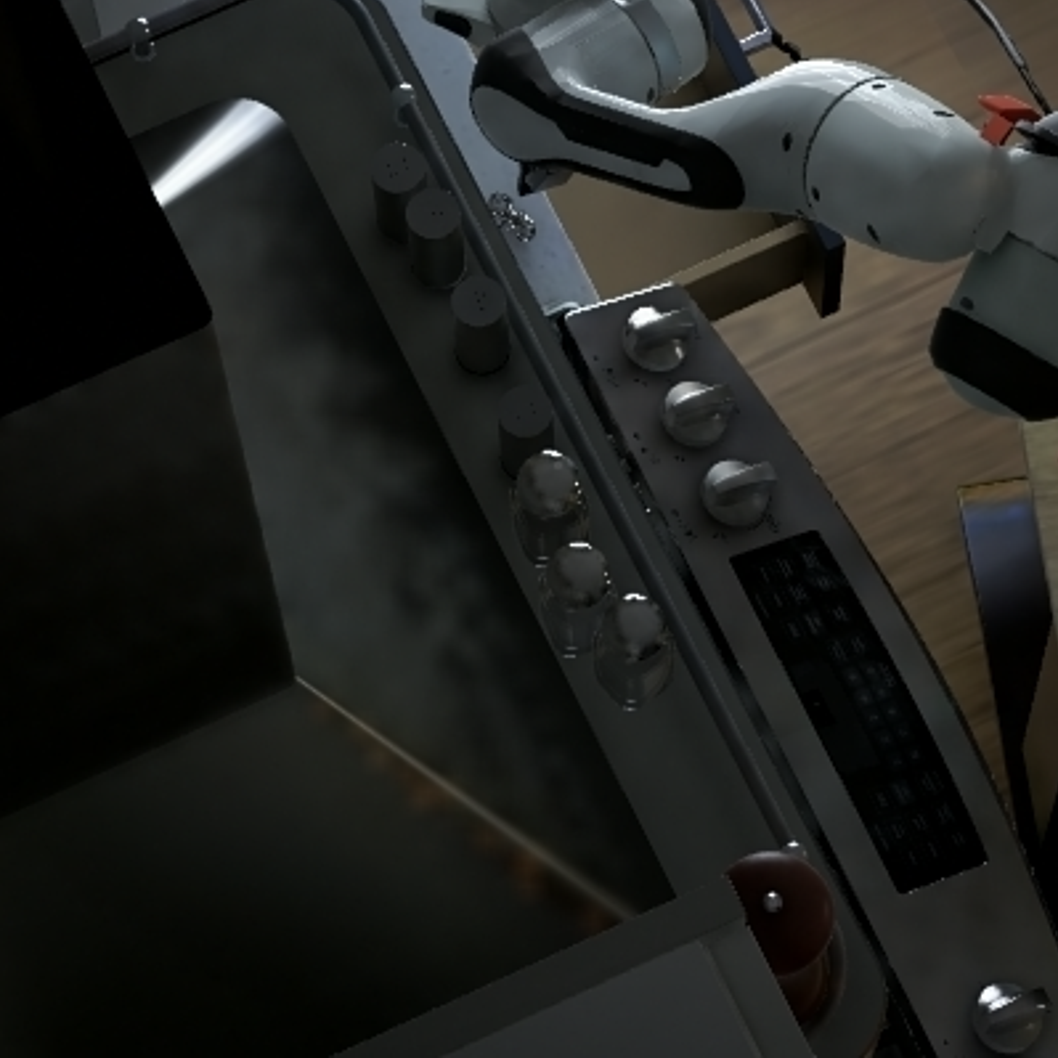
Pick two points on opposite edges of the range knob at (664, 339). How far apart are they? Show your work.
Physical size ≈ 5.3 cm
Opposite edges: (623, 339), (688, 339)
Size in pixels = 688 − 623 = 65 px
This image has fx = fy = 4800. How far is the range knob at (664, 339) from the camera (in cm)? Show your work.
Depth = focal length × physical size ÷ size in pixels = 4800 × 5.3 ÷ 65 = 391.4 cm
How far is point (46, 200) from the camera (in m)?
2.47
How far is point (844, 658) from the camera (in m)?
3.62
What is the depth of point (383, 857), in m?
2.56
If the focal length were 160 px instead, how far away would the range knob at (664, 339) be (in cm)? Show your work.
Depth = focal length × physical size ÷ size in pixels = 160 × 5.3 ÷ 65 = 13.0 cm
